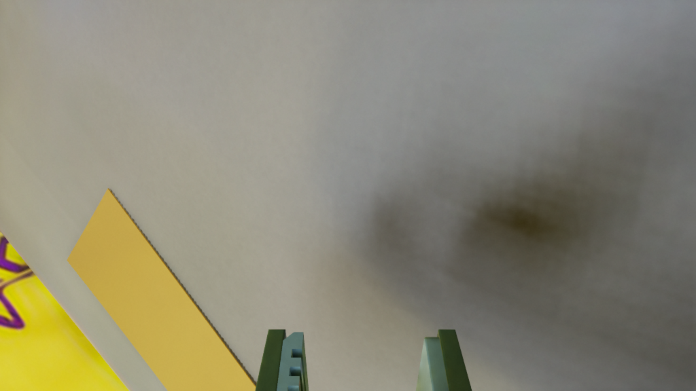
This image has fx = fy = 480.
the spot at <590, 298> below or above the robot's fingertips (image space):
above
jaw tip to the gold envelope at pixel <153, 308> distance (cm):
24.0
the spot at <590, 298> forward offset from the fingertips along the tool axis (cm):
3.6
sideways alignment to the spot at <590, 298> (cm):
7.1 right
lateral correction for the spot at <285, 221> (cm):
3.0 left
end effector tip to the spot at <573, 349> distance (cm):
8.8
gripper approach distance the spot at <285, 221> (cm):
9.7
